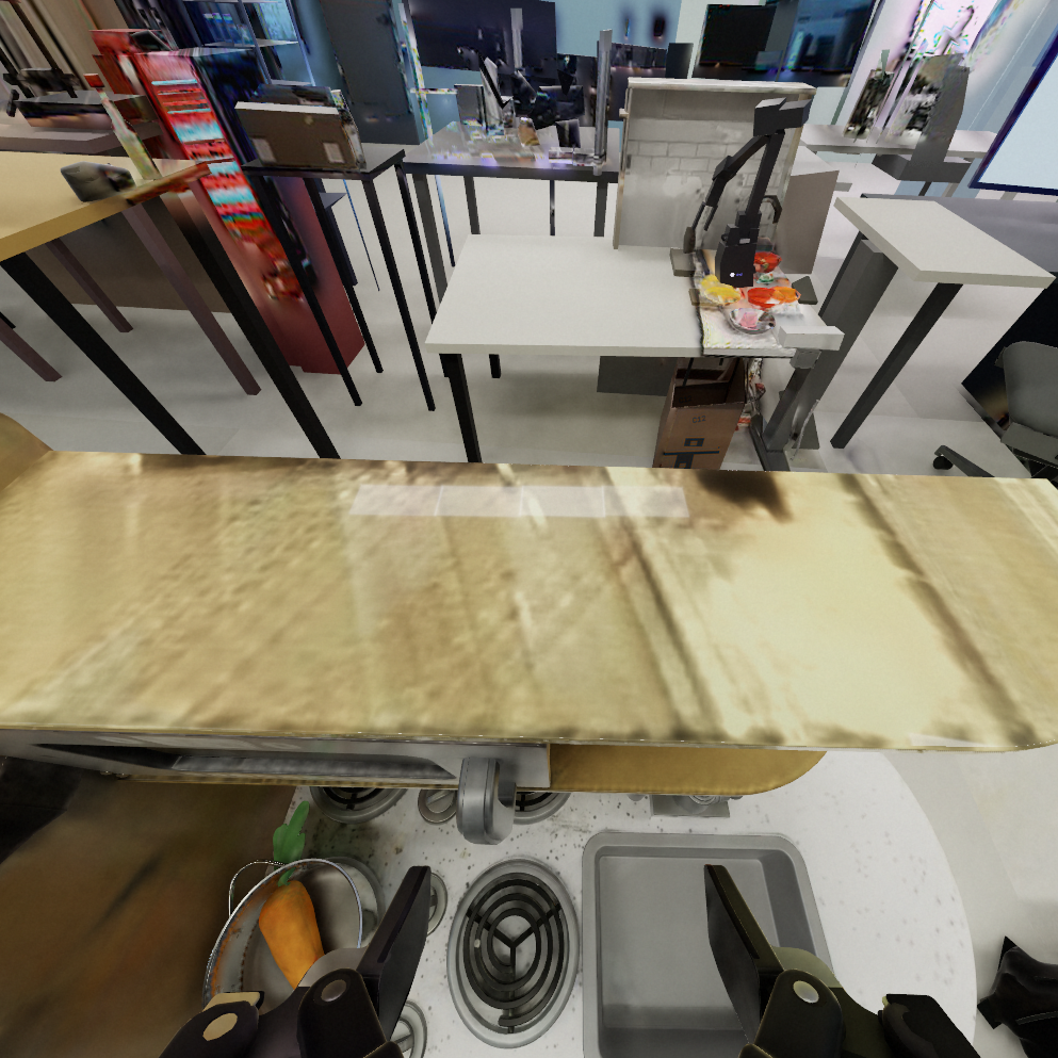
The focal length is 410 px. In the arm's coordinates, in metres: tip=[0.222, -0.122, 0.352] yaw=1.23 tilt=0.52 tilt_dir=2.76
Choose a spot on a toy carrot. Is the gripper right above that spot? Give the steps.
Toy carrot: at (300, 951)
Going straight down, the gripper lands at: (559, 851)
Offset right in the image: about -0.238 m
Offset up in the image: about -0.071 m
Image right, in the arm's axes = (cos(yaw), sin(yaw)) = (cos(1.23), sin(1.23)) = (0.334, 0.942)
Image up, in the arm's axes = (-sin(yaw), cos(yaw)) = (-0.942, 0.334)
Move = offset right * image right + offset up * image up = -0.238 * (0.334, 0.942) + (-0.071) * (-0.942, 0.334) = (-0.013, -0.248) m
Goal = tip + move = (0.222, -0.122) + (-0.013, -0.248) = (0.209, -0.370) m
Distance to move = sqrt((-0.013)^2 + (-0.248)^2) = 0.248 m
Lined up (within 0.02 m)? 0.248 >= 0.02, so no
